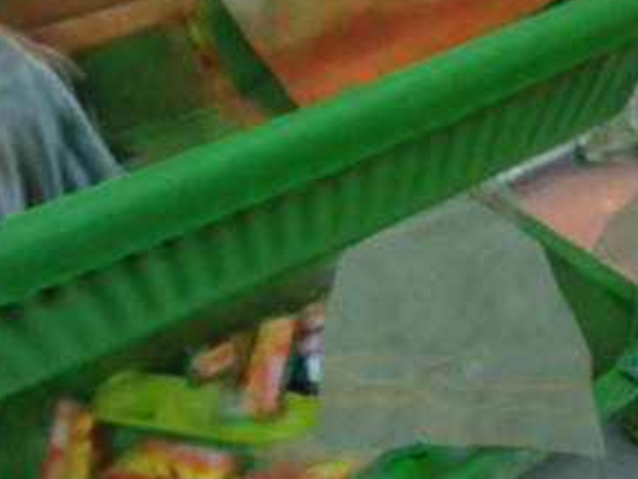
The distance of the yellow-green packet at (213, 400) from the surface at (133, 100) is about 158 mm.
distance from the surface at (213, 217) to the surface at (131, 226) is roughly 12 mm
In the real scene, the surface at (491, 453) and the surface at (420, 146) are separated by 124 mm, point to point.
